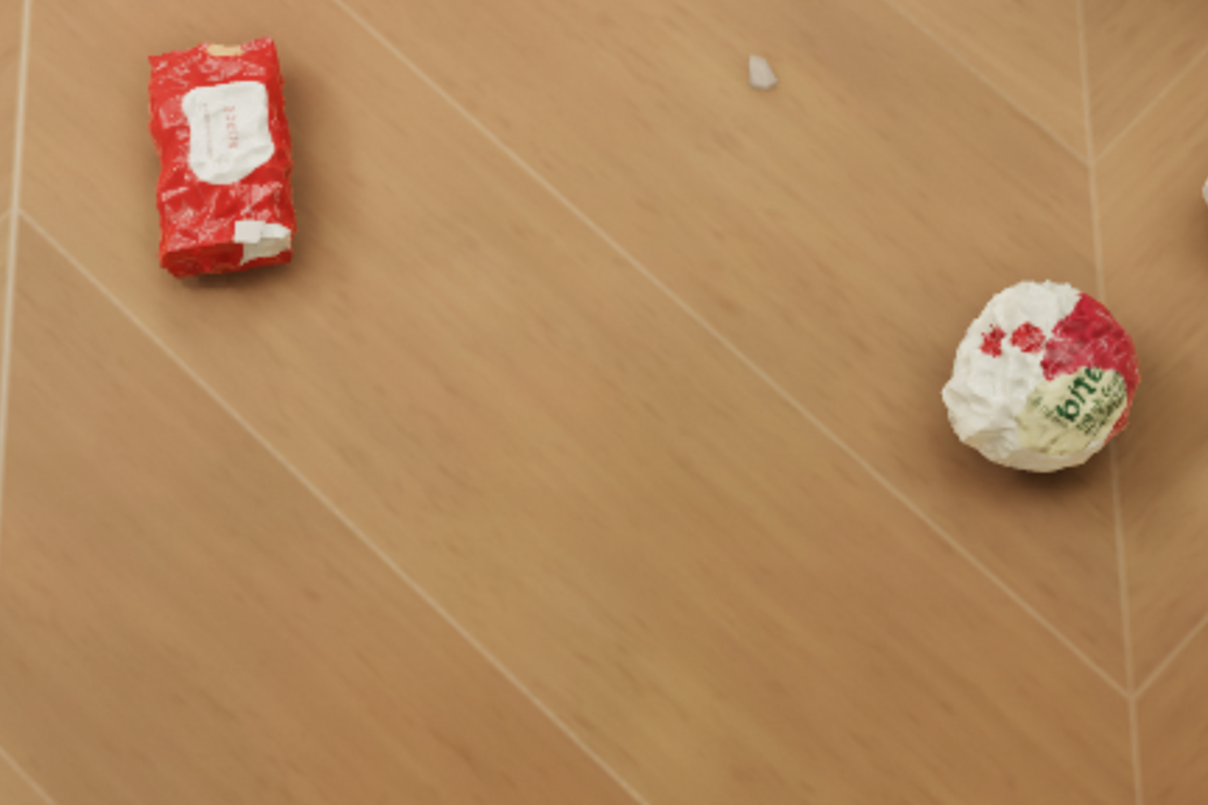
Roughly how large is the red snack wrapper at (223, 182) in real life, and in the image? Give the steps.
Physical size ≈ 8.6 cm
Edges: (214, 45), (229, 270)
Apparent size = √((229 − 214)² + (270 − 45)²) = 225 px
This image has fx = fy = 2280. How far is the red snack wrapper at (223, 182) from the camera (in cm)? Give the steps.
Depth = focal length × physical size / apparent size = 2280 × 8.6 / 225 = 87.1 cm
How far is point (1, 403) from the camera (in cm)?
83.4
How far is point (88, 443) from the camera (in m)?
0.828
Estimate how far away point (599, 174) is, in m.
0.847
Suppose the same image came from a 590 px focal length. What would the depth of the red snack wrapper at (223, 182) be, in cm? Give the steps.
Depth = focal length × physical size / apparent size = 590 × 8.6 / 225 = 22.6 cm
